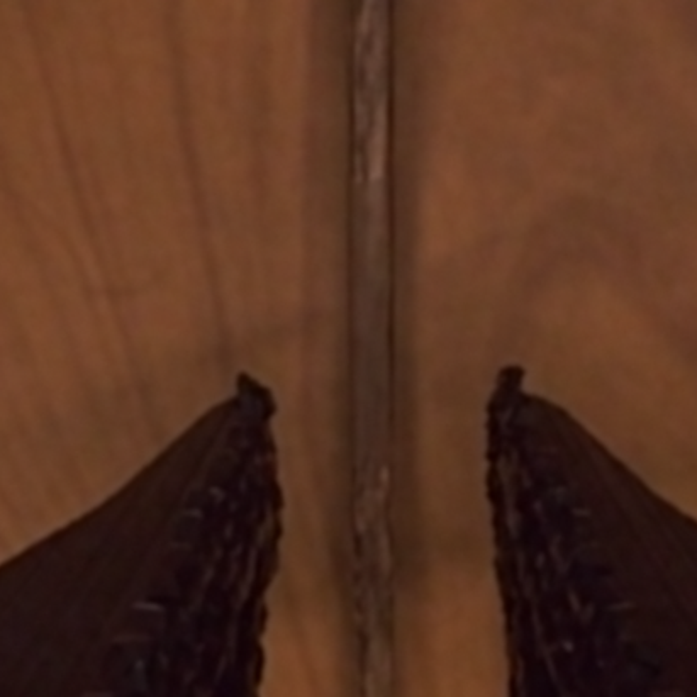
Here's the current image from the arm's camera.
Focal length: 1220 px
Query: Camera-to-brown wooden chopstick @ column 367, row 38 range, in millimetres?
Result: 123 millimeters
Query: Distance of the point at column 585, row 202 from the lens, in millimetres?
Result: 139 millimeters
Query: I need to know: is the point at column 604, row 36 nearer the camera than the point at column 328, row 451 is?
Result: yes
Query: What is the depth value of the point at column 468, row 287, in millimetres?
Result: 146 millimeters
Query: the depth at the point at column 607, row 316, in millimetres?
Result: 147 millimeters
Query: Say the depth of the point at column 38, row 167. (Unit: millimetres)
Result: 139 millimeters
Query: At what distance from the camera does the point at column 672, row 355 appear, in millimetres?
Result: 150 millimeters
